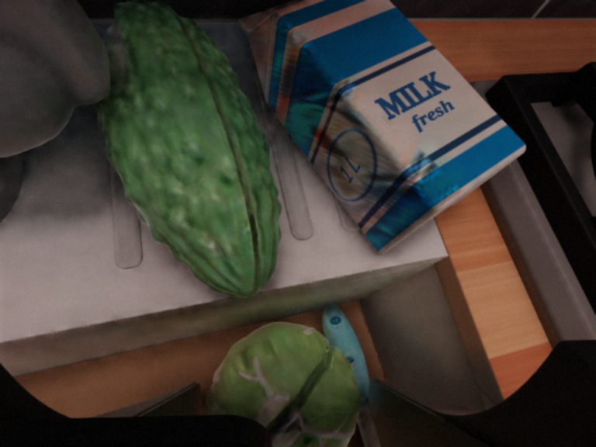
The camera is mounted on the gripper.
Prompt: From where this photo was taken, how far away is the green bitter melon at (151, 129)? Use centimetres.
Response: Approximately 8.1 cm.

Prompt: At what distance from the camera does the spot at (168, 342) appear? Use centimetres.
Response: Approximately 18.3 cm.

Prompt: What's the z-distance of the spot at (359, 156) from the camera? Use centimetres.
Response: Approximately 10.0 cm.

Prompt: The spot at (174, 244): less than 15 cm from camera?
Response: Yes.

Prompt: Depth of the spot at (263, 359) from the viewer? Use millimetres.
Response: Approximately 129 mm.

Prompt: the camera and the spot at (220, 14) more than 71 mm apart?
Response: Yes.

